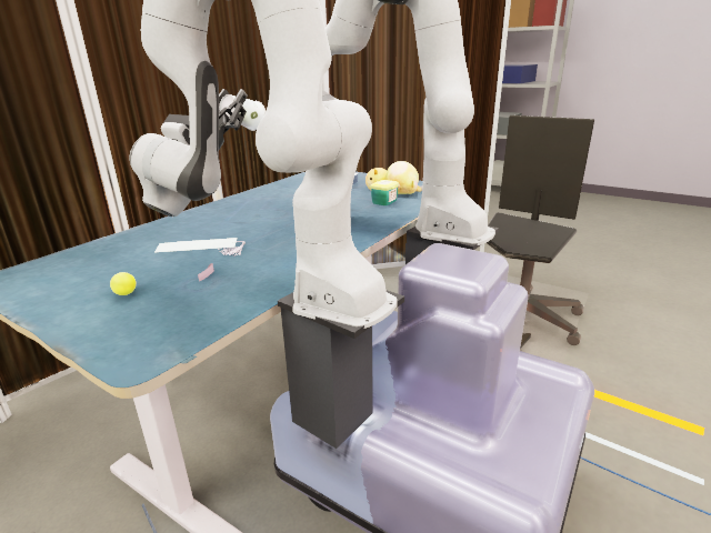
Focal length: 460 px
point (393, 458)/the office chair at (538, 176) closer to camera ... point (393, 458)
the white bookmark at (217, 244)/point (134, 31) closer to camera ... white bookmark at (217, 244)
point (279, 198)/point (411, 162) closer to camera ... point (279, 198)
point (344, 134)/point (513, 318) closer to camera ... point (344, 134)
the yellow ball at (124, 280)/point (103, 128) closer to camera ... yellow ball at (124, 280)
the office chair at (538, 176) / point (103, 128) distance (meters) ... 1.85
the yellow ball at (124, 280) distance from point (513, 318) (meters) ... 0.85
